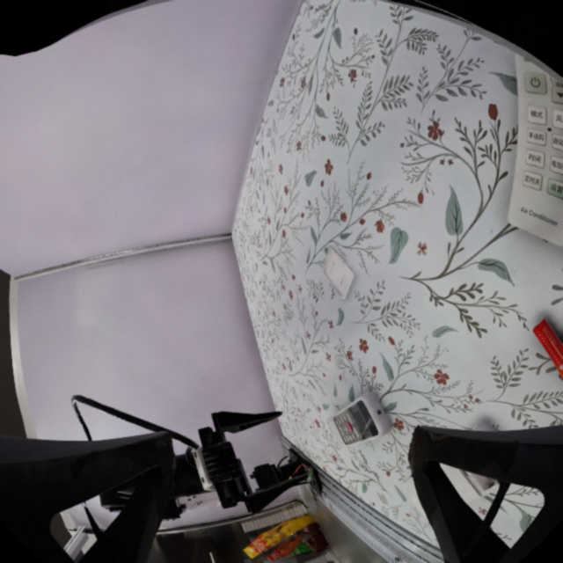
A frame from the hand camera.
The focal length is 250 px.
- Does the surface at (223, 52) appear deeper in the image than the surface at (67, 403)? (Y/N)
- N
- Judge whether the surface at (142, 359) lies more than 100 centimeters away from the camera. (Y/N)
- N
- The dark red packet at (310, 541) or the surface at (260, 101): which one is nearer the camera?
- The closer one is the surface at (260, 101).
